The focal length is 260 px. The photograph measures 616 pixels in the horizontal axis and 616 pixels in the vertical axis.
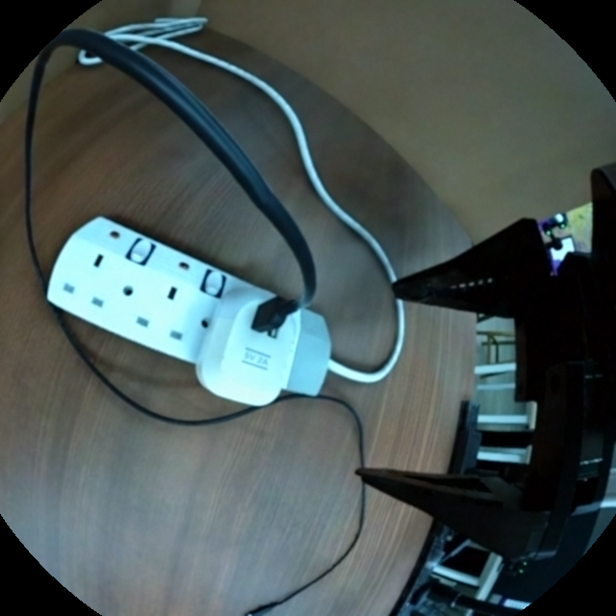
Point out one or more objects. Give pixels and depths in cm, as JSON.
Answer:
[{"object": "white charger adapter", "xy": [228, 363], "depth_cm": 12.2}, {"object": "black charger cable", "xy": [189, 114], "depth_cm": 2.3}, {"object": "black plug", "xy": [277, 312], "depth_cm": 10.9}, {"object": "white power strip", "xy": [173, 319], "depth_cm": 14.0}]

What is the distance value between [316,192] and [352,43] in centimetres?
28.5

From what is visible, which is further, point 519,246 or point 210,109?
point 210,109

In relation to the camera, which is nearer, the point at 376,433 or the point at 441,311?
the point at 376,433

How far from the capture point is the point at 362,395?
0.25 m

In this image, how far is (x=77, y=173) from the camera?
0.412 feet

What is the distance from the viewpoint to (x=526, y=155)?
292mm

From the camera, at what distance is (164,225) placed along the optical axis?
0.550 ft

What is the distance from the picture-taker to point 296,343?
18.5 centimetres

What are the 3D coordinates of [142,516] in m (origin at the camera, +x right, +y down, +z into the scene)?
(-0.121, 0.152, 0.114)

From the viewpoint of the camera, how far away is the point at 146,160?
0.16 m

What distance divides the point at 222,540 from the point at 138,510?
0.07 m

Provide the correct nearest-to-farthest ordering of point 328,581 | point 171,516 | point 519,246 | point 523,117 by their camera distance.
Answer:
point 519,246
point 171,516
point 328,581
point 523,117

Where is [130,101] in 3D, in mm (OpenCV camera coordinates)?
(-180, -209, 152)

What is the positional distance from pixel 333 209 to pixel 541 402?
257 millimetres

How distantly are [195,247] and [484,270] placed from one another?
0.19 metres

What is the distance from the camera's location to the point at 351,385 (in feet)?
0.79

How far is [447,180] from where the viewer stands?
431mm
